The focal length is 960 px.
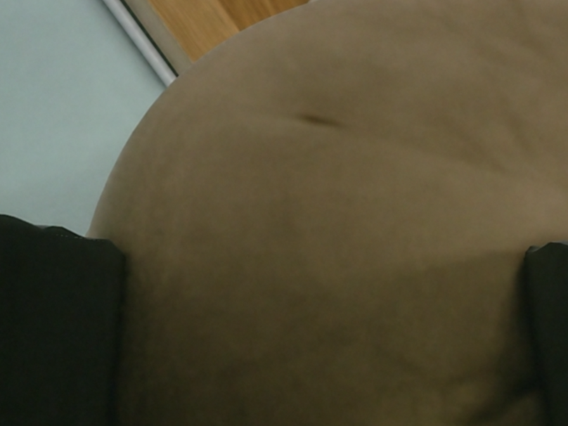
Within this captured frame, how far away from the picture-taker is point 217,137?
83 mm

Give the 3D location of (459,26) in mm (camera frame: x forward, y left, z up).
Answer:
(100, -18, 19)

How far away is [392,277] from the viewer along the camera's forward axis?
0.254ft

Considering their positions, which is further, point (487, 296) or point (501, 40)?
point (501, 40)

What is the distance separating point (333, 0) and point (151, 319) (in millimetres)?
41

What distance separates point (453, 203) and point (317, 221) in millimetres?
12

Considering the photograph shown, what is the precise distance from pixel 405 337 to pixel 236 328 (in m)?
0.013

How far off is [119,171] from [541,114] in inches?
1.58

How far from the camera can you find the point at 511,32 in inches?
3.96

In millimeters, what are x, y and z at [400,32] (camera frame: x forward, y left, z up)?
(97, -12, 18)

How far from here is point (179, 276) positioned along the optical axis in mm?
78

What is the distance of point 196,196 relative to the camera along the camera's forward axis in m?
0.080

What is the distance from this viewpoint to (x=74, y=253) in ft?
0.212

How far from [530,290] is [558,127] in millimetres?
20

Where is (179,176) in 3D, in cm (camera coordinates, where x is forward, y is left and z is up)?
(8.1, 0.9, 0.3)

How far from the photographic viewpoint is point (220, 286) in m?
0.077

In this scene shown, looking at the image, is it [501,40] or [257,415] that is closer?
[257,415]

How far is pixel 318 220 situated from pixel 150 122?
0.019m

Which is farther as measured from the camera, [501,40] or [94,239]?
[501,40]

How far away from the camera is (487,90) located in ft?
0.303

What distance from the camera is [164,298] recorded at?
3.05 inches
